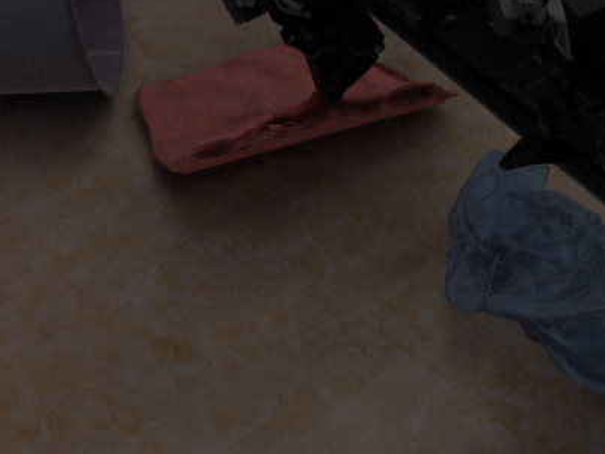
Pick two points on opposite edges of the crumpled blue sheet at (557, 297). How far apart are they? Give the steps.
Physical size ~ 12.8 cm
Endpoints: (530, 340), (604, 223)
Apparent size = sqrt((604 - 530)**2 + (340 - 223)**2) = 138 px
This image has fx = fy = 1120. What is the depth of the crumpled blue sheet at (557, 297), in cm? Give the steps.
Depth = focal length * physical size / apparent size = 1120 * 12.8 / 138 = 103.9 cm
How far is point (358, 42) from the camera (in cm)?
106.5
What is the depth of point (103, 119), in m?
1.305
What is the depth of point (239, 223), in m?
1.183
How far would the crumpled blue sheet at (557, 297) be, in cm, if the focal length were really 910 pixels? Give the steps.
Depth = focal length * physical size / apparent size = 910 * 12.8 / 138 = 84.4 cm
